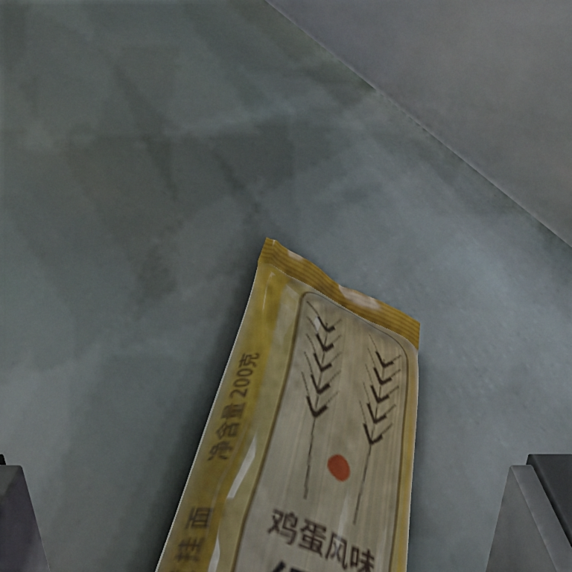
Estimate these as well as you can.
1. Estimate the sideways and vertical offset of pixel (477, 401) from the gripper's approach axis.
The gripper should go 8.7 cm right and 9.7 cm down.
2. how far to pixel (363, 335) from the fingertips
15.5 cm from the fingertips.
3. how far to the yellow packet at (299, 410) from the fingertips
11.1 cm from the fingertips.
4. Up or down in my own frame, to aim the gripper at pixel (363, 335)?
For pointing at pixel (363, 335), the required vertical shift in the gripper's frame is down.
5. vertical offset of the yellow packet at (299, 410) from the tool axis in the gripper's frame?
It's 5.6 cm down.
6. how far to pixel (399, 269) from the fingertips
22.9 cm from the fingertips.
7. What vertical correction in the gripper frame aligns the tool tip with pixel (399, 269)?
The TCP, moving up or down in the gripper's frame to center on pixel (399, 269), needs to go 6.2 cm down.
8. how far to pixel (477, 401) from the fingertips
20.0 cm from the fingertips.
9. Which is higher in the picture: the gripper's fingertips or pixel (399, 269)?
In the picture, pixel (399, 269) appears higher than the gripper's fingertips.
